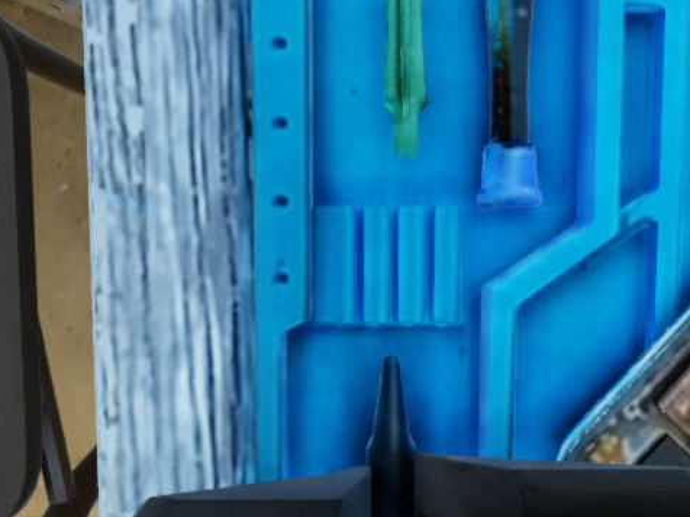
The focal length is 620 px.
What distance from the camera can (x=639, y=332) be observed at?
13.0 centimetres

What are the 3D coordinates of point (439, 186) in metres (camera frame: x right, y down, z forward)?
(0.020, -0.015, 0.129)

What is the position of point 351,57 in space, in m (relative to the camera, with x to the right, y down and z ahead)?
(0.002, -0.042, 0.127)

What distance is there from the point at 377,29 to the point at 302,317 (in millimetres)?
61

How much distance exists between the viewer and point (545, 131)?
0.418ft

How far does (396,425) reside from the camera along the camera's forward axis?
0.398 ft

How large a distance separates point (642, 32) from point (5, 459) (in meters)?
0.41

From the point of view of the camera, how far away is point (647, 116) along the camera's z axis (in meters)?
0.13

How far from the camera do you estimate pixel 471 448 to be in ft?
0.44

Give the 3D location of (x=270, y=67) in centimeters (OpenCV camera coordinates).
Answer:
(-1.4, -3.7, 11.8)

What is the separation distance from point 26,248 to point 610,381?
35.9 cm

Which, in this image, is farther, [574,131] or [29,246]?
[29,246]

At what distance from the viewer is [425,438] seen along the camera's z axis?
5.25 inches

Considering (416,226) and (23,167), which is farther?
(23,167)

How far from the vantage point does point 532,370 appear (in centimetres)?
13.2

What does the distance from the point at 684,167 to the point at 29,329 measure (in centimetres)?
37.9

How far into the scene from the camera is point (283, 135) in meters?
0.12

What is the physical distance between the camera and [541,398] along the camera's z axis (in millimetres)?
132

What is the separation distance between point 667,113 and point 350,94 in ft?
0.21

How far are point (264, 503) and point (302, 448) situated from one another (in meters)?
0.08
